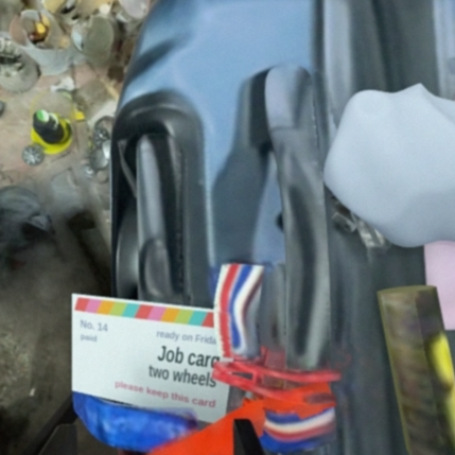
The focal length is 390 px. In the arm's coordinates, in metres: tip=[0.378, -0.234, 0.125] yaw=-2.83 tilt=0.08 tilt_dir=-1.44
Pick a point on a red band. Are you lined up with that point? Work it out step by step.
Red band: pixel (261, 390)
Going straight down, the gripper lands at: (159, 399)
Error right in the picture ~ 0.048 m
Error up in the picture ~ 0.011 m
Picture right, in the arm's axes = (cos(yaw), sin(yaw)) = (cos(-2.83), sin(-2.83)) = (-0.952, -0.307)
Picture up, in the arm's axes = (-sin(yaw), cos(yaw)) = (0.307, -0.952)
Move = error right * picture right + error up * picture up = 0.048 * (-0.952, -0.307) + 0.011 * (0.307, -0.952) = (-0.042, -0.025) m
New position = tip + move = (0.378, -0.234) + (-0.042, -0.025) = (0.336, -0.259) m
Distance to move = sqrt((-0.042)**2 + (-0.025)**2) = 0.049 m
Lined up (within 0.02 m)? 0.049 >= 0.02, so no
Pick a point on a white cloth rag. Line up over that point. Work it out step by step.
White cloth rag: pixel (424, 179)
Going straight down, the gripper lands at: (159, 399)
Error right in the picture ~ 0.122 m
Error up in the picture ~ 0.106 m
Picture right, in the arm's axes = (cos(yaw), sin(yaw)) = (cos(-2.83), sin(-2.83)) = (-0.952, -0.307)
Picture up, in the arm's axes = (-sin(yaw), cos(yaw)) = (0.307, -0.952)
Move = error right * picture right + error up * picture up = 0.122 * (-0.952, -0.307) + 0.106 * (0.307, -0.952) = (-0.084, -0.138) m
New position = tip + move = (0.378, -0.234) + (-0.084, -0.138) = (0.294, -0.372) m
Distance to move = sqrt((-0.084)**2 + (-0.138)**2) = 0.162 m
Lined up to begin with (within 0.02 m)? 0.162 >= 0.02, so no
